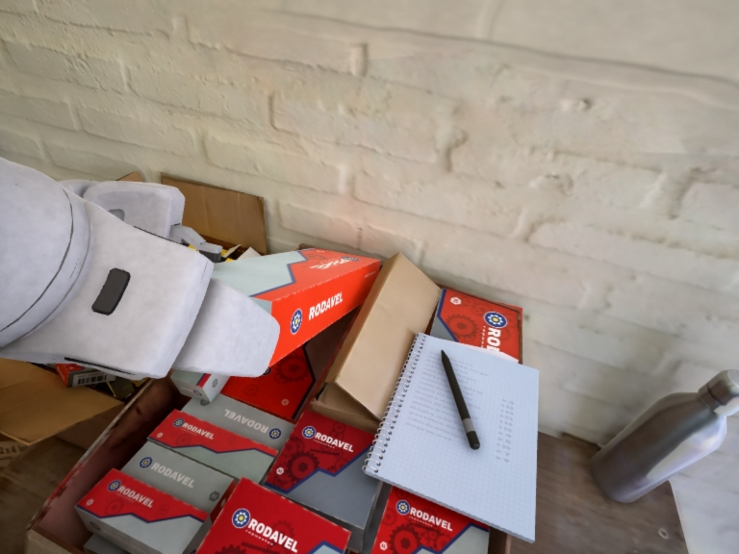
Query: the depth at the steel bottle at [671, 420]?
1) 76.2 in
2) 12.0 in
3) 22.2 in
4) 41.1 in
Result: 3
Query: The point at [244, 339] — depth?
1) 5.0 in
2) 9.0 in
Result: 2
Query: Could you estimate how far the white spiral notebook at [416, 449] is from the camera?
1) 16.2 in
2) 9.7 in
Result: 1
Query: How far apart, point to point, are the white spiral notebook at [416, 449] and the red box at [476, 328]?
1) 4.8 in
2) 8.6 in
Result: 2
